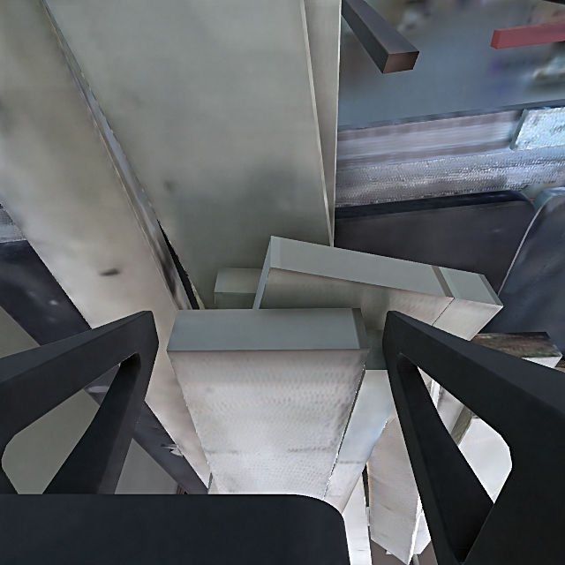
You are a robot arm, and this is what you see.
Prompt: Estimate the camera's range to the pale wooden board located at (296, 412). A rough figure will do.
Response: 13 centimetres

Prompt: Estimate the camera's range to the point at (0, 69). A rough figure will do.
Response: 12 centimetres

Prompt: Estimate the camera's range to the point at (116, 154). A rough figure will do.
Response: 15 centimetres

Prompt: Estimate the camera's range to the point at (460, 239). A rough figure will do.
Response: 20 centimetres

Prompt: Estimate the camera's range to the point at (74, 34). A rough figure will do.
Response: 9 centimetres

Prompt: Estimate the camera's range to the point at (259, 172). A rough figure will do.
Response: 12 centimetres

